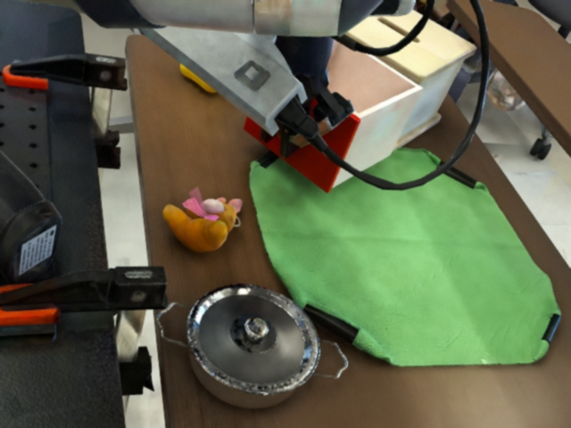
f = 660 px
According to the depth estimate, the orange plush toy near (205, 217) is 571 millimetres from the camera.
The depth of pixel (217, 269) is 568 millimetres.
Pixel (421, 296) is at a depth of 612 millimetres.
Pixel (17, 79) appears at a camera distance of 591 millimetres.
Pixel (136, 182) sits 1699 millimetres from the camera.
